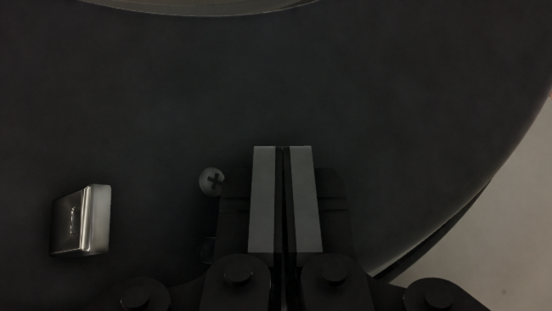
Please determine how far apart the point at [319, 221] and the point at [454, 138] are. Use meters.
0.09 meters.
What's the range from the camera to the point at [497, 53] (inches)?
9 inches.
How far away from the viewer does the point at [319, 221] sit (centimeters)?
15 centimeters.
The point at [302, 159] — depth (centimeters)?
16 centimeters.
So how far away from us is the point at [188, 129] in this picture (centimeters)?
17 centimeters.
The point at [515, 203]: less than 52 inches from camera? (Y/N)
Y.
